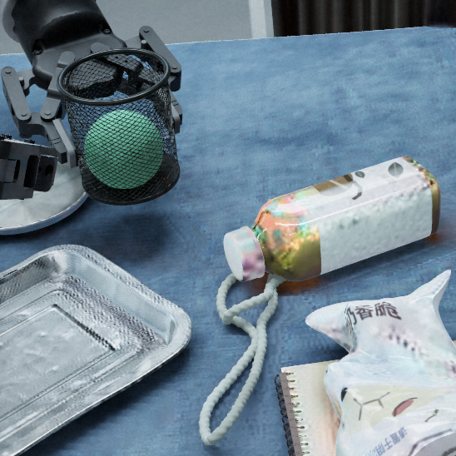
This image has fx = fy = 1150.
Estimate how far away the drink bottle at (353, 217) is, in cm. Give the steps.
Physical span ~ 15.4 cm
Opposite edges: (261, 248), (440, 188)
Span in pixels = sqrt((440 - 261)**2 + (248 - 188)**2) = 189 px
Depth = focal length * physical span / span in pixels = 1150 * 15.4 / 189 = 93.7 cm
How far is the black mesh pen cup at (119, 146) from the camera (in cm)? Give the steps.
Physical span ~ 12.8 cm
Opposite edges: (110, 48), (125, 205)
Span in pixels = sqrt((125 - 110)**2 + (205 - 48)**2) = 158 px
Depth = focal length * physical span / span in pixels = 1150 * 12.8 / 158 = 93.2 cm
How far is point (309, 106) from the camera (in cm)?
114.6
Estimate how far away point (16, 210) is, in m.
1.036
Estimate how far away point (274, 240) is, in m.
0.885
